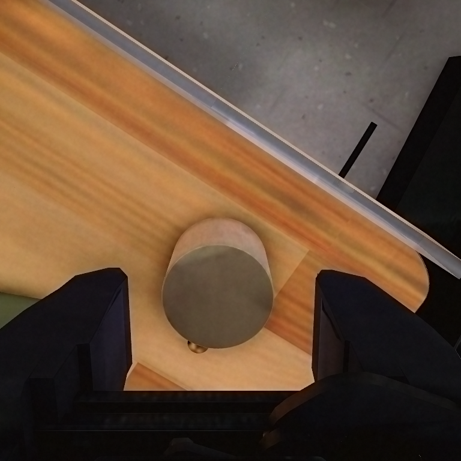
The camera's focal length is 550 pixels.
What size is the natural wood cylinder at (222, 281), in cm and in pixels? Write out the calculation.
Actual size: about 3.8 cm
Endpoints: (201, 346), (242, 222)
Apparent size = sqrt((242 - 201)^2 + (346 - 222)^2) = 131 px
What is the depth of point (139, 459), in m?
0.064
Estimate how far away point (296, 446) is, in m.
0.066
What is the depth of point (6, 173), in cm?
16.1
